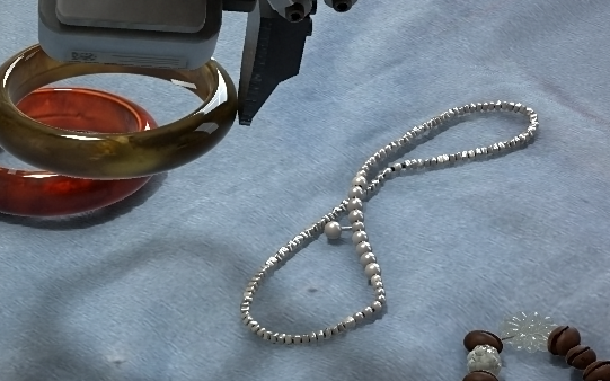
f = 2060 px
The camera is separated from the glossy brown bangle at 114,156 by 58.9 centimeters.
Between the silver beaded necklace at 365,189 and point 89,175, the one that comes first in depth is point 89,175.
The distance from the camera to point 99,171 is 59.0 centimeters.
The picture puts point 187,147 at a depth of 59.7 centimeters.
Point 15,73 is at a depth of 62.6 centimeters.
